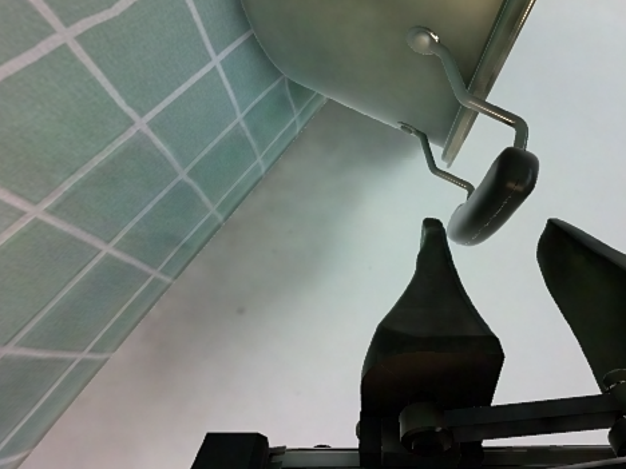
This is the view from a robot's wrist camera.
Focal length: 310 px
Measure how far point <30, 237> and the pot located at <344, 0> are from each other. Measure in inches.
Approximately 5.7 inches
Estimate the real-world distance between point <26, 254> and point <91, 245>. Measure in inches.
Approximately 0.9 inches
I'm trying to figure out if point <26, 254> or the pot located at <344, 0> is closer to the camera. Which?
The pot located at <344, 0>
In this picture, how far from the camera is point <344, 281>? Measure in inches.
Approximately 9.0 inches
